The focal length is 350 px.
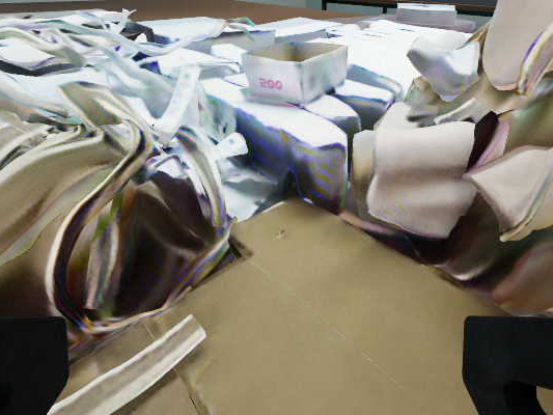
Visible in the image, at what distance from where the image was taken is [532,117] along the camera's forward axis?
0.874 ft

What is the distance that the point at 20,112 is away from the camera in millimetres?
331

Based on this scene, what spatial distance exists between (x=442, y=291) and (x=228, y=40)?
81.2 cm

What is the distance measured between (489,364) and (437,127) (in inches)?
10.45

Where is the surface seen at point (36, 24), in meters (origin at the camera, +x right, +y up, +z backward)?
(-0.265, 0.203, -0.409)

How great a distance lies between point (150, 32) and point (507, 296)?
2.720 feet

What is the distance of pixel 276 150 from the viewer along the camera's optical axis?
42.2cm

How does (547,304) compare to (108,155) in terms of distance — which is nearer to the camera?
(547,304)

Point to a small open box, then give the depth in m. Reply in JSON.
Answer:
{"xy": [269, 74], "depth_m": 0.435}

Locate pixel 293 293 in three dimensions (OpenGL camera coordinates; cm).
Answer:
(1.3, -6.7, -27.9)

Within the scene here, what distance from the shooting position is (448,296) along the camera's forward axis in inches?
10.63

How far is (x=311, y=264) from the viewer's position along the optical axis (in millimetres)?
306

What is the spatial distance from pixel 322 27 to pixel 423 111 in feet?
4.143

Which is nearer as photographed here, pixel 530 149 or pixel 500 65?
pixel 530 149

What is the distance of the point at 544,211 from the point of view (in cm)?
18.9

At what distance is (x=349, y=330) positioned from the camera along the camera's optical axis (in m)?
0.248

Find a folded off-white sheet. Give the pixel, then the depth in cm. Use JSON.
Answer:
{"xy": [435, 157], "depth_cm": 28.4}

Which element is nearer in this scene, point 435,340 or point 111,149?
point 435,340

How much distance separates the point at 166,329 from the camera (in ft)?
0.837
